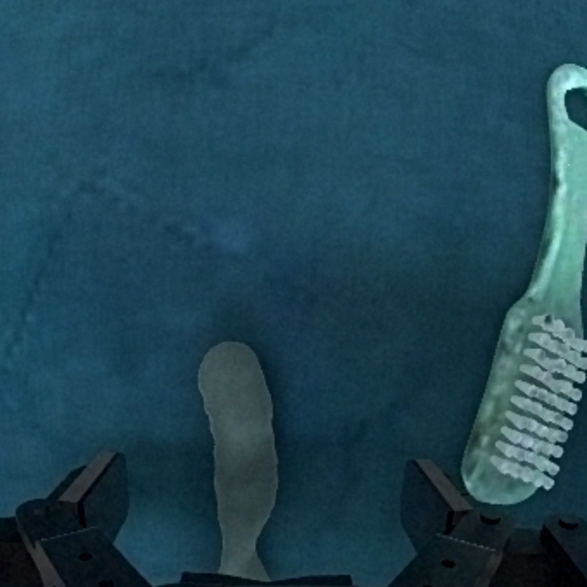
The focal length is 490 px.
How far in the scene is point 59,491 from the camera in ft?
0.356

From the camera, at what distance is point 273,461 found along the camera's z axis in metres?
0.145

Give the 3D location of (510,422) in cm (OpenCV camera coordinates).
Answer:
(7.7, 4.4, 15.5)

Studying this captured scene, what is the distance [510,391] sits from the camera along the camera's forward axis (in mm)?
154

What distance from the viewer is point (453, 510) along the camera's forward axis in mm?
102

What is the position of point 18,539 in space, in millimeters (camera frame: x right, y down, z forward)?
(-59, 52, 83)

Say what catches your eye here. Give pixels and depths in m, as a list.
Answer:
- grey stick (233, 401): 0.136 m
- mint green brush (520, 366): 0.153 m

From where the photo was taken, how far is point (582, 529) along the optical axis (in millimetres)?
86

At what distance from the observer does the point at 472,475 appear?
0.508 ft

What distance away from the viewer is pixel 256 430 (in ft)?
0.451

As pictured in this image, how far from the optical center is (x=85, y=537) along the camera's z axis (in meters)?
0.073
